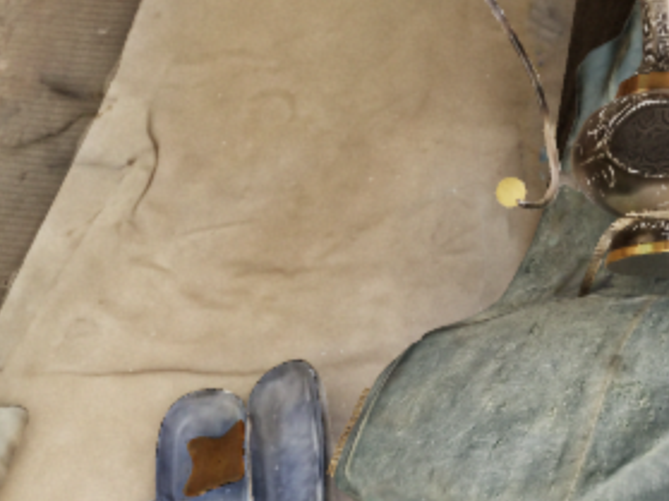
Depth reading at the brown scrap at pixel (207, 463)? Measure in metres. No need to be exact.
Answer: 2.2
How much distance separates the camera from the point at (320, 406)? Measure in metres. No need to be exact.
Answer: 2.2
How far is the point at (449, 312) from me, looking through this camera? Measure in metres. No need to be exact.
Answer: 2.2
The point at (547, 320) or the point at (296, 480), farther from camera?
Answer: point at (296, 480)
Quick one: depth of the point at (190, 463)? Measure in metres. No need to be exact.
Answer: 2.2
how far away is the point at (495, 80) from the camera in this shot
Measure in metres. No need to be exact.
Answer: 2.3
